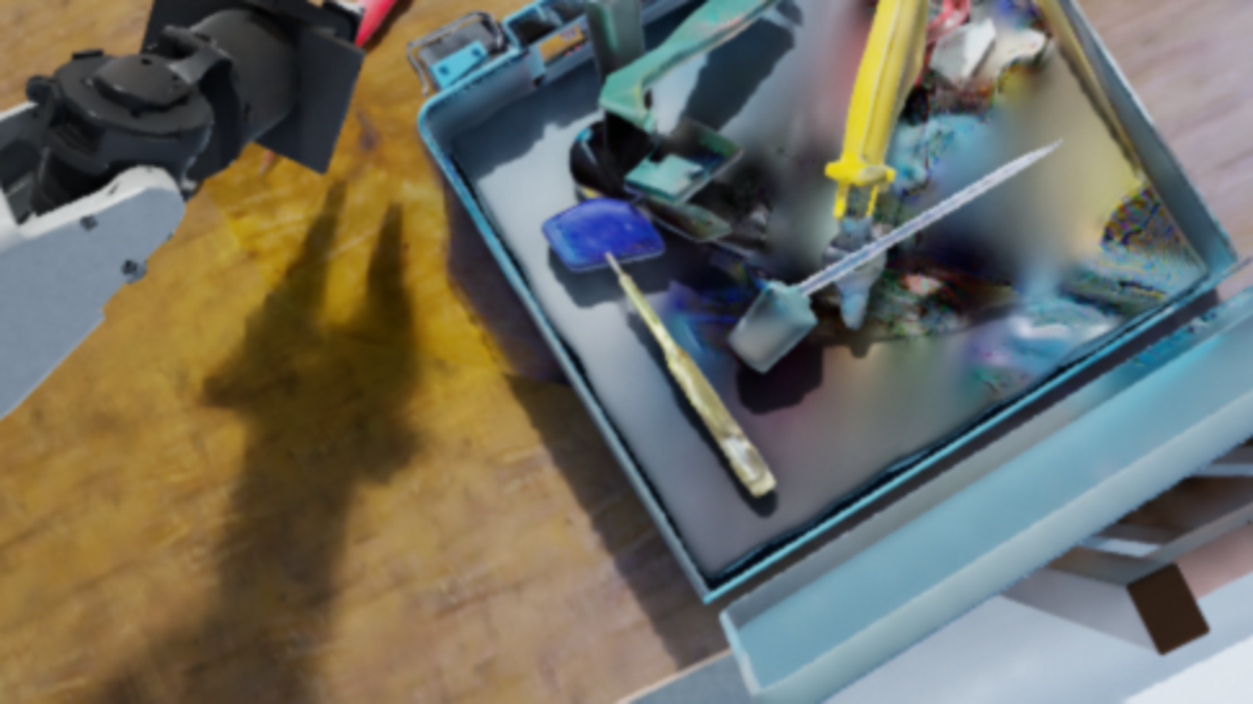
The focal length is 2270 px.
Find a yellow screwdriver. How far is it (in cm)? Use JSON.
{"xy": [725, 426], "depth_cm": 114.1}
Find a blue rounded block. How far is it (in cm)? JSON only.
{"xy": [589, 228], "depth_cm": 115.2}
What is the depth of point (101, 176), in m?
0.91
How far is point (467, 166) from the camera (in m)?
1.19
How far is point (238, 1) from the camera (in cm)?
103.3
